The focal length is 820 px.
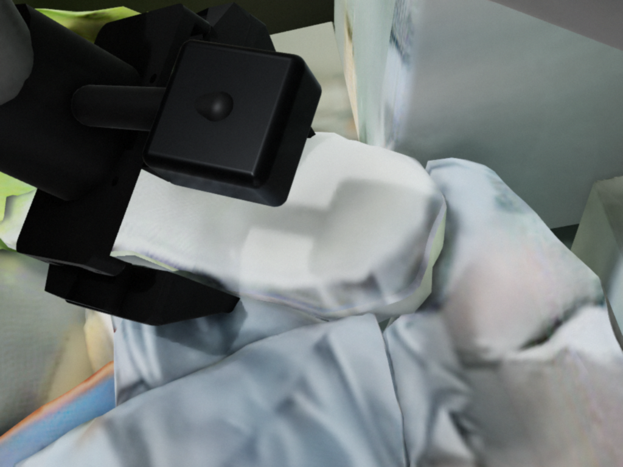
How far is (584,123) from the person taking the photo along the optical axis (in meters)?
0.356

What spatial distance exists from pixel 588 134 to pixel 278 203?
18.3cm

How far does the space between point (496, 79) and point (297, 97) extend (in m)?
0.116

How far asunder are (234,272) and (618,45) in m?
0.309

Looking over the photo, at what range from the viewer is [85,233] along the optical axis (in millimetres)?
289

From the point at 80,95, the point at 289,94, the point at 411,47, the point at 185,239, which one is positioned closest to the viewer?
the point at 289,94

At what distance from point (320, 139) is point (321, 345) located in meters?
0.100

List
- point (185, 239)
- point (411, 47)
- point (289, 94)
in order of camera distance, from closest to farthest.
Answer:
point (289, 94)
point (411, 47)
point (185, 239)

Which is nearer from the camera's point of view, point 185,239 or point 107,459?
point 107,459

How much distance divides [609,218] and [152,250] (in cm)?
21.2

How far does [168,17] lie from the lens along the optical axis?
30.4 cm

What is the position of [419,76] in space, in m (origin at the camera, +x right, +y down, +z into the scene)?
(0.041, -0.060, 0.311)

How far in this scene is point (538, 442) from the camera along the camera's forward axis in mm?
295

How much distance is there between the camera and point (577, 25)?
0.037 metres

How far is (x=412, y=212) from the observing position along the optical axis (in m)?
0.317

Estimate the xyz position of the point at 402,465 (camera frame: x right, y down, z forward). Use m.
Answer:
(0.033, 0.084, 0.296)

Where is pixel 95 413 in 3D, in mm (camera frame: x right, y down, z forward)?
(-92, 77, 349)

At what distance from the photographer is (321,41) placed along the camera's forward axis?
0.455 meters

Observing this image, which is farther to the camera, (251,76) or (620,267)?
(620,267)

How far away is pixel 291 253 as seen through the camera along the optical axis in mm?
329

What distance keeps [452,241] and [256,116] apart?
12.4 centimetres

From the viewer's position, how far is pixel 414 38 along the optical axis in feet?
0.958

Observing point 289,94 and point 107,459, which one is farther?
point 107,459
